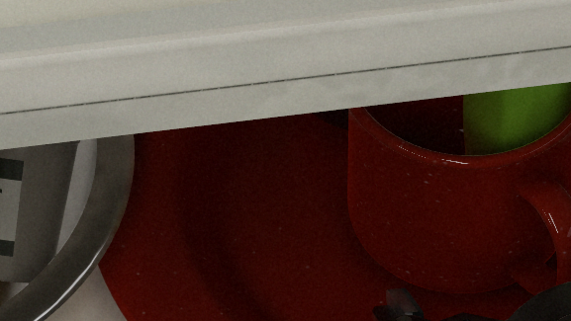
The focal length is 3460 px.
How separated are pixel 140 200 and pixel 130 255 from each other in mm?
25

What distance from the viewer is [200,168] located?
4.080ft

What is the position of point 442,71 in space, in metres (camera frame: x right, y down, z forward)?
(0.043, -0.025, 0.954)

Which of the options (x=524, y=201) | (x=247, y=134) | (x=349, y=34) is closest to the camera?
(x=349, y=34)

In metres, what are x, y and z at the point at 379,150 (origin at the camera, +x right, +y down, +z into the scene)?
(0.032, -0.003, 1.170)

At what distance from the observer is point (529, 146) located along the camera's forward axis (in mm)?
1152

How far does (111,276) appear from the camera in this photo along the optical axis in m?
1.20

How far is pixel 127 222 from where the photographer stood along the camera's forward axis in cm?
121.4

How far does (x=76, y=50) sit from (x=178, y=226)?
0.973 ft

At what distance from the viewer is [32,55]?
0.93 meters

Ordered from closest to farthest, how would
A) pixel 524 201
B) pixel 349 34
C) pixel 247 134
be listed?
pixel 349 34 → pixel 524 201 → pixel 247 134

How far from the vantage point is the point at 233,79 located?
3.091 ft

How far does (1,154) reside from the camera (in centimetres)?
116.0

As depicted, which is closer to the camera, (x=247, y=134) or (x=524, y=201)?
(x=524, y=201)

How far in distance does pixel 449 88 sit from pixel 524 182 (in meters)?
0.21

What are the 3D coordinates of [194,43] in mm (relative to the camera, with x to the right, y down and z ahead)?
(-24, -31, 929)

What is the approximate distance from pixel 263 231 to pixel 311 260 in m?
0.02

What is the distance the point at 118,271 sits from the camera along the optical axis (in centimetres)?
119.8

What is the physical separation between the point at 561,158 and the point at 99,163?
157 mm

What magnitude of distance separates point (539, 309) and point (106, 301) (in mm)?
244

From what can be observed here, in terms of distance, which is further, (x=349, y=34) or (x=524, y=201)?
(x=524, y=201)

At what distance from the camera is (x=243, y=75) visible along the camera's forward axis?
0.94 metres
